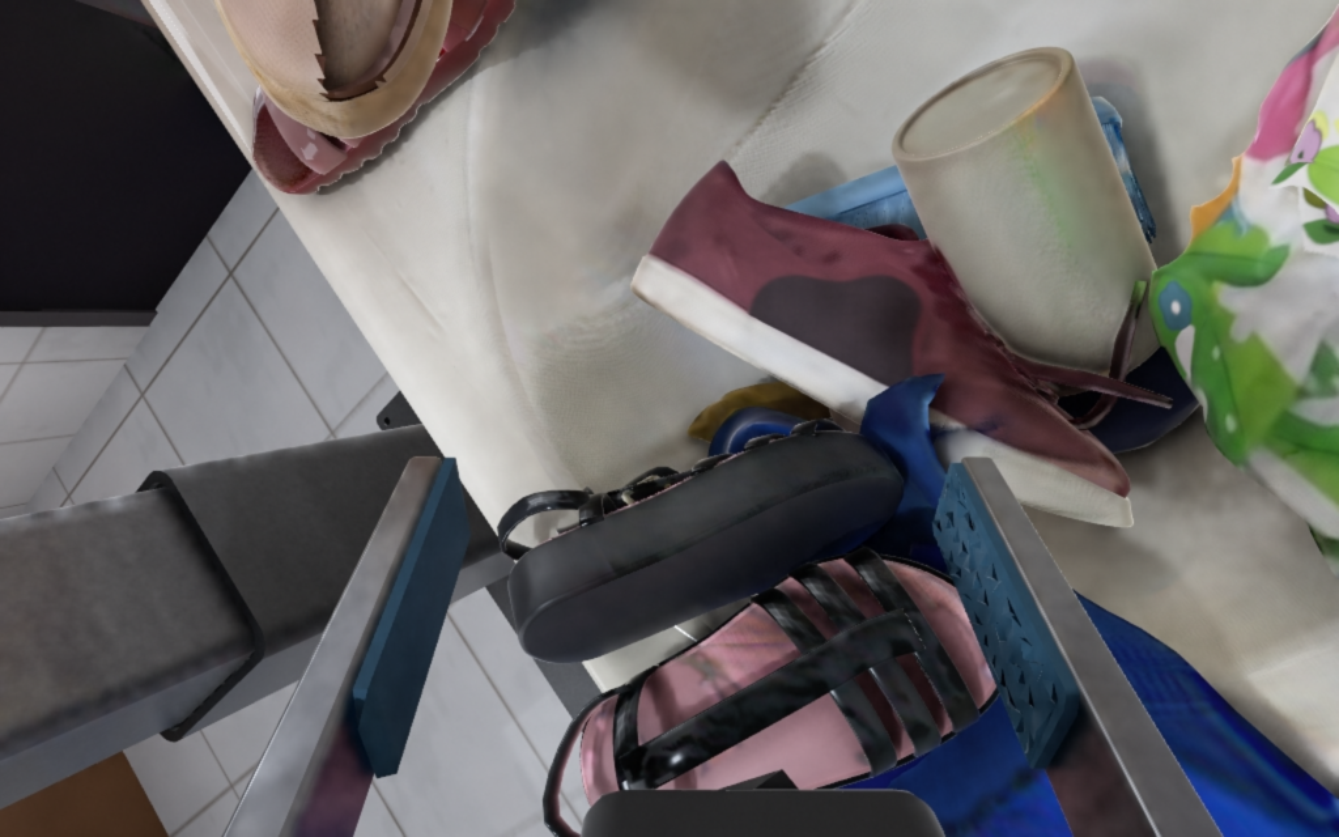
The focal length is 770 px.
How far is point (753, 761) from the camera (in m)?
0.286
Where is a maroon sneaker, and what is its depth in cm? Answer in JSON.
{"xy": [790, 288], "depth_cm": 35.3}
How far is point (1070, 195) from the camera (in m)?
0.298
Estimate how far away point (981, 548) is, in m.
0.133
